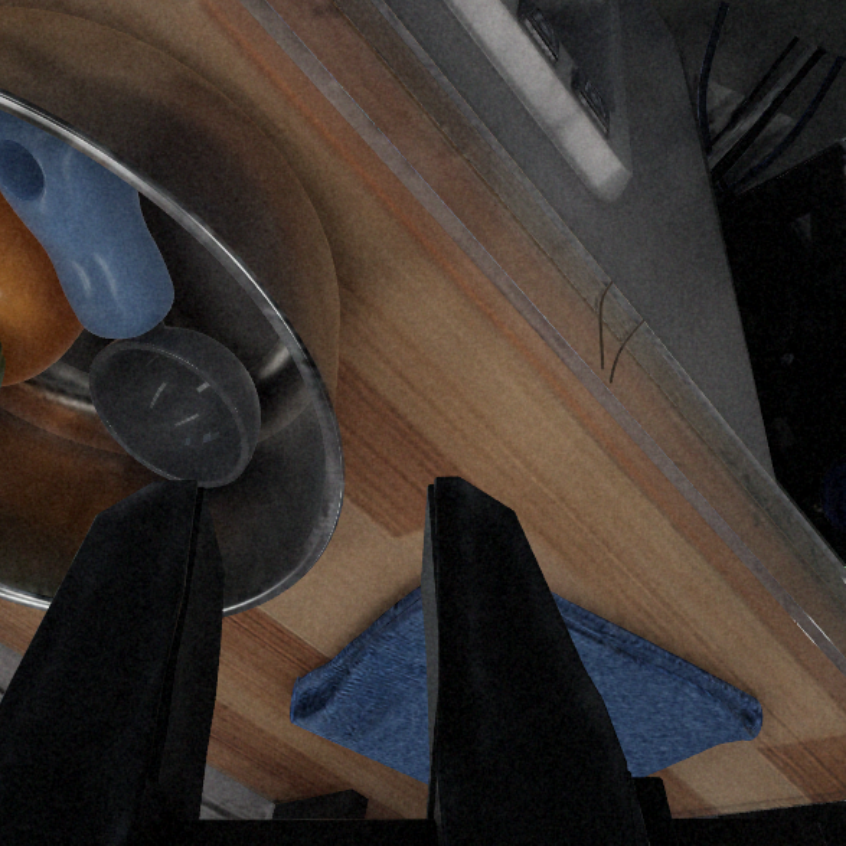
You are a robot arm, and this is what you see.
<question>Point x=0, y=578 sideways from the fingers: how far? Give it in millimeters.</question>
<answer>70 left</answer>
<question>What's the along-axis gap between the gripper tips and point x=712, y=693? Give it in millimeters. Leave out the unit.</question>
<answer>39</answer>
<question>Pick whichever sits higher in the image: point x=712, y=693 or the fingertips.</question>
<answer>the fingertips</answer>
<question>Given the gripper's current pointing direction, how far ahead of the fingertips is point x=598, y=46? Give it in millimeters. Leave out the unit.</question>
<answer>274</answer>
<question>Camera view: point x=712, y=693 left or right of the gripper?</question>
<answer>right</answer>
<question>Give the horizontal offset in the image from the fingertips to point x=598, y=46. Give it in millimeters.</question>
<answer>96 right</answer>
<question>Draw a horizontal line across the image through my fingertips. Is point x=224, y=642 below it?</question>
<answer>yes</answer>
